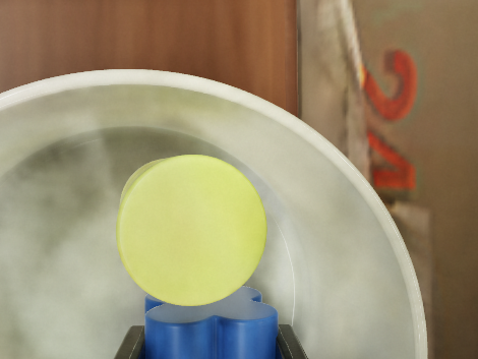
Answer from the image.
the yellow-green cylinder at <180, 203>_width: 0.029 m
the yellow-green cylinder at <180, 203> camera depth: 0.090 m
